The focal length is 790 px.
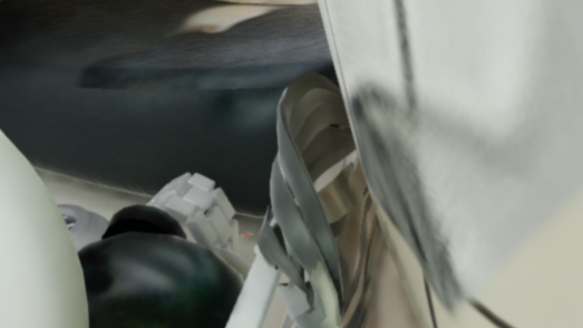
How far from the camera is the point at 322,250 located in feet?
0.380

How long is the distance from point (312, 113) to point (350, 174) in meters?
0.042

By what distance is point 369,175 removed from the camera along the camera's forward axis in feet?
0.445

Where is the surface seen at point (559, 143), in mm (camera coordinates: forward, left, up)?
(83, -27, 2)

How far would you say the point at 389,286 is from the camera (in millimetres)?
203

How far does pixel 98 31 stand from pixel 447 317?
195 mm

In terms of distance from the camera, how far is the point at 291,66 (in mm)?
219

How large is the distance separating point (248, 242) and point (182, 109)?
48 mm

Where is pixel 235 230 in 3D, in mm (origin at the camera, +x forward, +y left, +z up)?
(198, 14, -17)

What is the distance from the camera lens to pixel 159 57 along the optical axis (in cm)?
24.3

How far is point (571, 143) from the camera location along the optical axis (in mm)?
82

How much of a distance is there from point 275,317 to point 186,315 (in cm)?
4.2

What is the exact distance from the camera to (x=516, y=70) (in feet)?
0.280

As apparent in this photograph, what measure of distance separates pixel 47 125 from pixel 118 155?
28 mm

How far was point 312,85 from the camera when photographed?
17.0cm

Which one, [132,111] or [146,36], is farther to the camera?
[146,36]

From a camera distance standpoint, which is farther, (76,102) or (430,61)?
(76,102)

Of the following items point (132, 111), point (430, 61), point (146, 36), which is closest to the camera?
point (430, 61)

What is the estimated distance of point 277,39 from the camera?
9.89 inches

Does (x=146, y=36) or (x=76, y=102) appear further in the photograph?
(x=146, y=36)

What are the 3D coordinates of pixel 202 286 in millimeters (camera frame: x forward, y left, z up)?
(145, 16, -22)

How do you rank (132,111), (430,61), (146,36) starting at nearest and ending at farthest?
(430,61), (132,111), (146,36)

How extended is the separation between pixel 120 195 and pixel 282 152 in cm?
14.8
